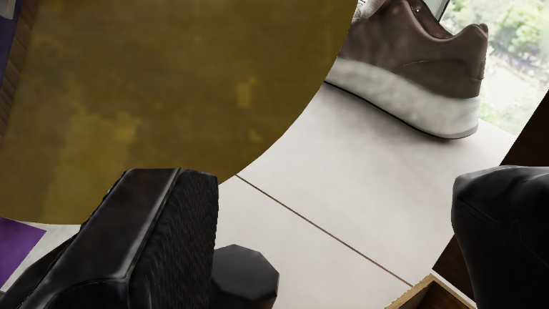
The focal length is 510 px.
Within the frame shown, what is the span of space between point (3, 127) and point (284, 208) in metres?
0.183

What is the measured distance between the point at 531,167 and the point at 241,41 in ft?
0.392

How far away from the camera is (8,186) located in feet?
0.580

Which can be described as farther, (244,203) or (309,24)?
(244,203)

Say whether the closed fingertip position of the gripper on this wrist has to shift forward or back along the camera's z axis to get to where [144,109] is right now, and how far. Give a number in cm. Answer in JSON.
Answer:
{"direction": "forward", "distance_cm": 8.1}

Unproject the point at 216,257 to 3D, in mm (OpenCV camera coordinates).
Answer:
(-22, 39, 194)

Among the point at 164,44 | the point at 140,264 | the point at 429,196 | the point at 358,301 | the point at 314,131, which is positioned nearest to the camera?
the point at 140,264

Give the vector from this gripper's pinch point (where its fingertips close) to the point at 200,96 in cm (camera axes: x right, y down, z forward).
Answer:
(-3.5, -2.8, 8.1)

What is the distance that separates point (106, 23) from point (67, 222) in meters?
0.070

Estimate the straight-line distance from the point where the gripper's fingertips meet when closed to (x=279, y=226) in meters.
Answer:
0.214

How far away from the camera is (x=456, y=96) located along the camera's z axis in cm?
49.5

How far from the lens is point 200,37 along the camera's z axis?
0.171 m

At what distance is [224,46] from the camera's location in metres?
0.171

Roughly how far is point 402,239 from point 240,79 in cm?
20.4

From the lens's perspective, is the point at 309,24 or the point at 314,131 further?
the point at 314,131

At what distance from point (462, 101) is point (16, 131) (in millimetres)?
424

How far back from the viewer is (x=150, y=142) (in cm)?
17.6

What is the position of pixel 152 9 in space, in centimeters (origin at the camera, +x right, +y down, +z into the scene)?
(-4.1, -4.8, 16.9)

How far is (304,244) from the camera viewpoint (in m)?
0.296

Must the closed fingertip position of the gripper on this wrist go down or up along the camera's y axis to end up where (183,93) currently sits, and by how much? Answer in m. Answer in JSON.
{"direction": "up", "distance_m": 0.029}

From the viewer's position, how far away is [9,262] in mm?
183

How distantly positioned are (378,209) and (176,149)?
0.214 metres

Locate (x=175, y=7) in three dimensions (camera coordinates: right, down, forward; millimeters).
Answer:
(-33, -49, 169)

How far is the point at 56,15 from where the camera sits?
16.9 cm

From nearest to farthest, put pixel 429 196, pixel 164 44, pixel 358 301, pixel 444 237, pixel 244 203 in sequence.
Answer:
pixel 164 44
pixel 358 301
pixel 244 203
pixel 444 237
pixel 429 196

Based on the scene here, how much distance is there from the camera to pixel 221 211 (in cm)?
29.8
